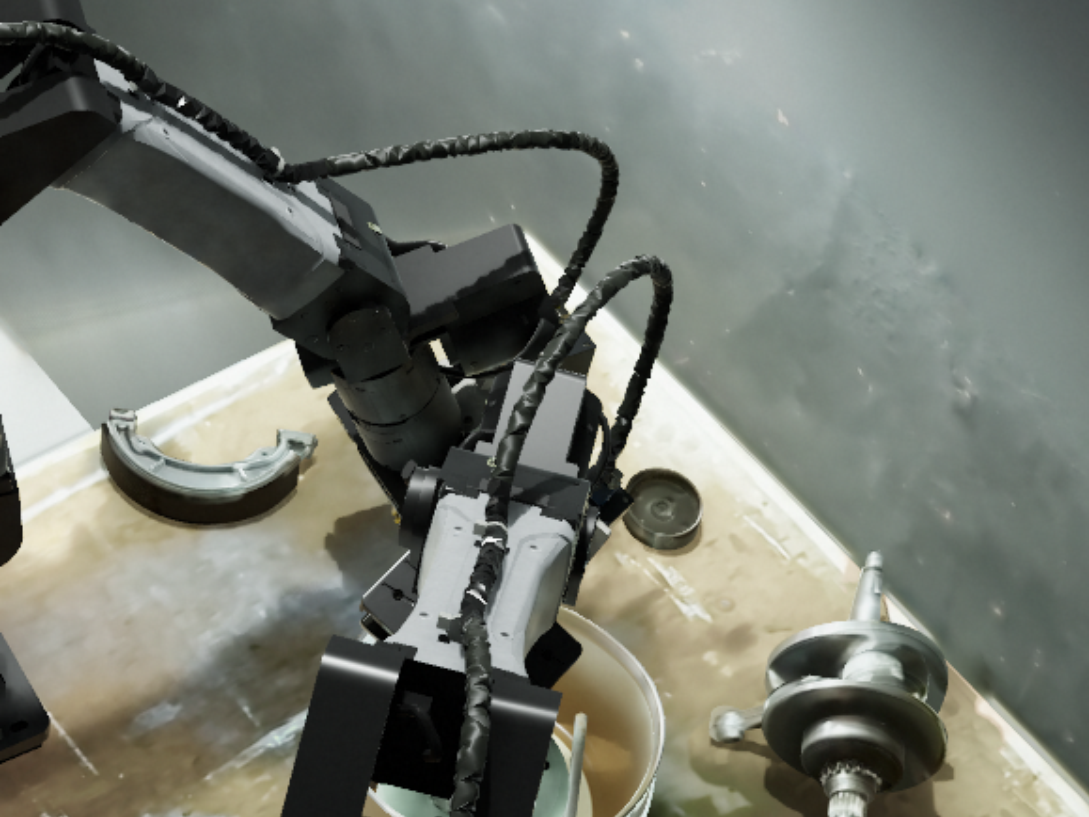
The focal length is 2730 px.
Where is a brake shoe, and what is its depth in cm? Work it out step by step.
Position in the image: (239, 494)
Endpoints: (103, 459), (296, 484)
Size in the image = √((296 - 103)² + (484 - 459)²) = 195 px
Physical size ≈ 11.6 cm
Distance from the camera = focal length × physical size / size in the image = 2730 × 11.6 / 195 = 162.4 cm
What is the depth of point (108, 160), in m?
1.26
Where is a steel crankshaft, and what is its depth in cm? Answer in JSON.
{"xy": [877, 695], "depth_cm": 150.0}
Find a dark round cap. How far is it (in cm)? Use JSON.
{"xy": [678, 524], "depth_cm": 168.2}
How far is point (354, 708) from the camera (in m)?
1.01
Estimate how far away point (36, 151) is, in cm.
122.6
